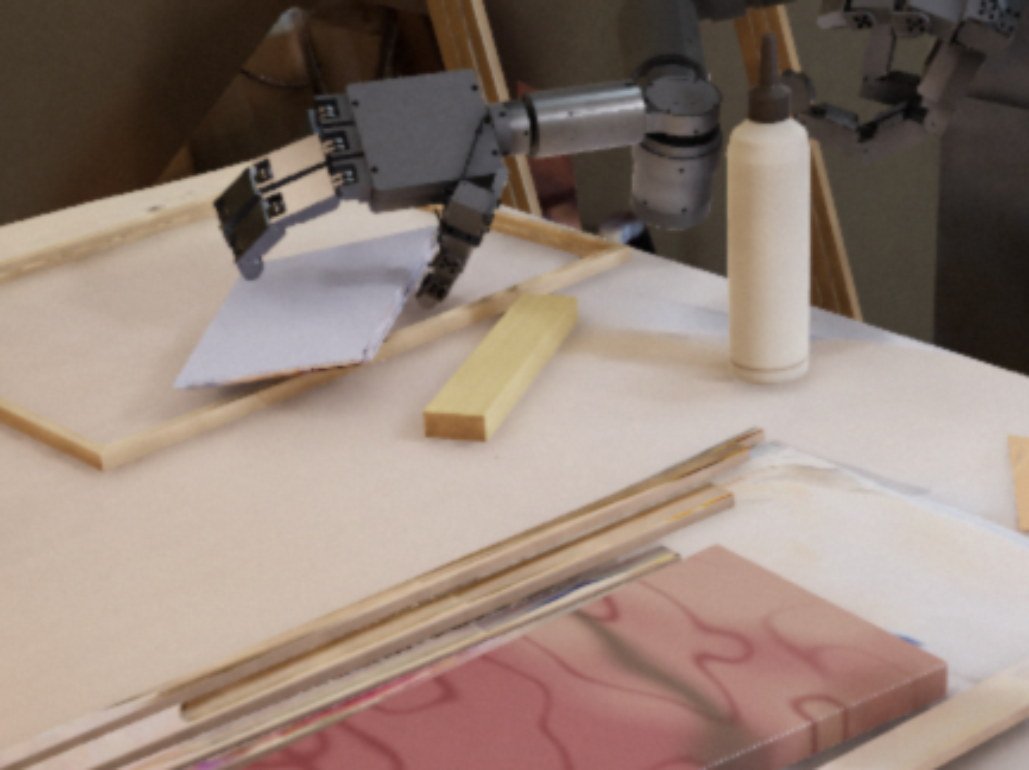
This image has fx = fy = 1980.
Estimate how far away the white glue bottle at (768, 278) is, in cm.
141.1
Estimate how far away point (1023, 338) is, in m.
1.713
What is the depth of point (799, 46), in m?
3.297
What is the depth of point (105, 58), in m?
2.465
